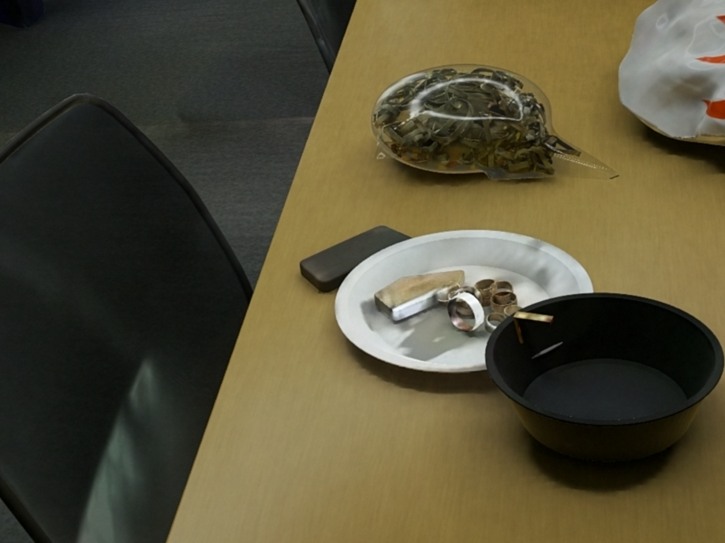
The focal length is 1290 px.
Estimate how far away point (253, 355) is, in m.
1.17
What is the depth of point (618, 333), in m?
1.07
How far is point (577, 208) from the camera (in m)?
1.30
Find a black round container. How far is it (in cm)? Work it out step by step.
Pixel: (611, 396)
Endpoints: (490, 377), (720, 377)
Apparent span = 720 - 490 = 230 px
Physical span ≈ 16.8 cm
Depth = focal length × physical span / apparent span = 1290 × 16.8 / 230 = 94.2 cm
